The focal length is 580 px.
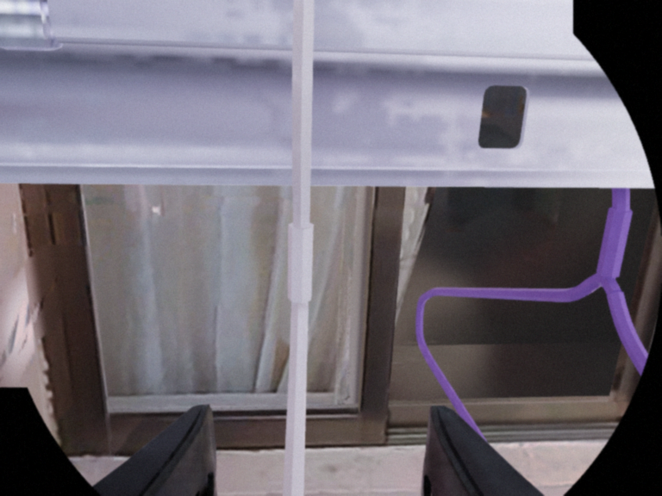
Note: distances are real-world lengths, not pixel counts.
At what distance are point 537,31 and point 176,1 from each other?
0.101 metres

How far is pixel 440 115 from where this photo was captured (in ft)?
0.594

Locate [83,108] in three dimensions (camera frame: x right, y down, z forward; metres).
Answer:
(-0.072, -0.041, 0.169)

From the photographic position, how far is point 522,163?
0.189 m

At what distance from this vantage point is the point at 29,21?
0.150 metres

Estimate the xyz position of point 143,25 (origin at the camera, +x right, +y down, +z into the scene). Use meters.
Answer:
(-0.050, -0.060, 0.155)

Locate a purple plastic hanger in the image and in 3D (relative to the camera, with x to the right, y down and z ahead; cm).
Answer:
[611,234], at (10.2, -0.5, 21.0)

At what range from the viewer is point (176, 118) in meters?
0.173

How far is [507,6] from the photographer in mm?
163

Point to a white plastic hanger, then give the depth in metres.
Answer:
(301, 69), 0.142 metres

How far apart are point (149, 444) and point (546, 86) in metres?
0.156

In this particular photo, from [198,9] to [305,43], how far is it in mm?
36

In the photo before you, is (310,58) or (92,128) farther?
(92,128)

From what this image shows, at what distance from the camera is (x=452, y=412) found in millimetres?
103

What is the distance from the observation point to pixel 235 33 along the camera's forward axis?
0.159 metres

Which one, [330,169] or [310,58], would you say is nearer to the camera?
[310,58]

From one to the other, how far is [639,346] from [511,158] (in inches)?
3.18

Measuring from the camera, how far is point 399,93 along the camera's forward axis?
0.177 metres
